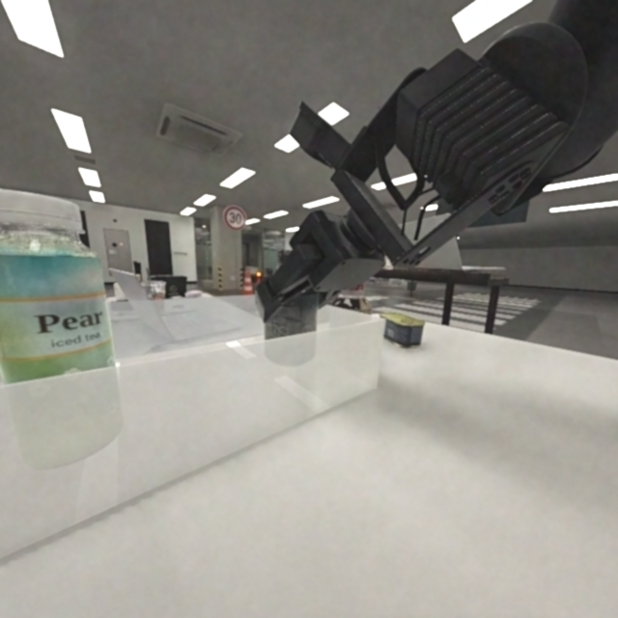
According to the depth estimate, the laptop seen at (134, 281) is 61.0 centimetres from the camera.
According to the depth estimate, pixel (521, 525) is 13.3 centimetres from the camera.
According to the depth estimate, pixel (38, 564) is 11.0 centimetres from the camera.
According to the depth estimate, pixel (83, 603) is 9.8 centimetres from the camera.
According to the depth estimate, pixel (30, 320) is 13.4 centimetres from the camera.
